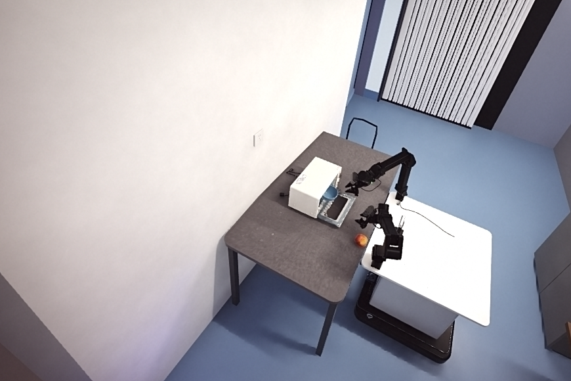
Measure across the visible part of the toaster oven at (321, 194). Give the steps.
Actual size ~ 39.5 cm
Edges: (311, 217), (335, 164)
Apparent size = sqrt((335 - 311)**2 + (217 - 164)**2) = 58 px
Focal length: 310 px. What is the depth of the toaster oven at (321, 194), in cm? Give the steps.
Distance = focal length * actual size / apparent size = 310 * 39.5 / 58 = 211.1 cm
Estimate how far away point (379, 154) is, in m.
2.649
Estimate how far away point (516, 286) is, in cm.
268.2
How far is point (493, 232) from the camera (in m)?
3.144
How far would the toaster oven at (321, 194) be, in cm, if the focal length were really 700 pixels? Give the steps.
Distance = focal length * actual size / apparent size = 700 * 39.5 / 58 = 476.7 cm
